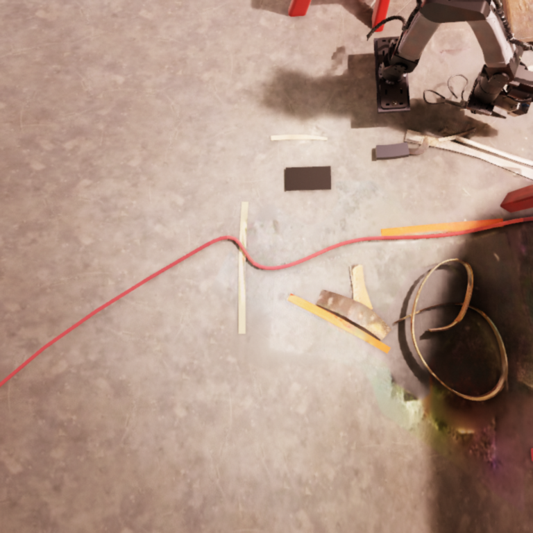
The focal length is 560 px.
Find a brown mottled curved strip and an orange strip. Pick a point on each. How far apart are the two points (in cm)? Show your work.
Brown mottled curved strip: pixel (339, 302), depth ≈ 152.7 cm
Orange strip: pixel (291, 296), depth ≈ 154.9 cm
Gap across the image ≈ 13.1 cm
Depth gap = 154.9 − 152.7 = 2.2 cm
Straight-line distance = √(gap across the image² + depth gap²) = √(13.1² + 2.2²) = 13.3 cm
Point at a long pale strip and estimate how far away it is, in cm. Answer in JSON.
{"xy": [500, 164], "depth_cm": 154.7}
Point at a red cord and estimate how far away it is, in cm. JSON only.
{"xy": [344, 243], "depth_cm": 154.9}
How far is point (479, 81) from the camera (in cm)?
142.5
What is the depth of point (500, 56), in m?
1.205
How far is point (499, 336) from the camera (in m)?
1.467
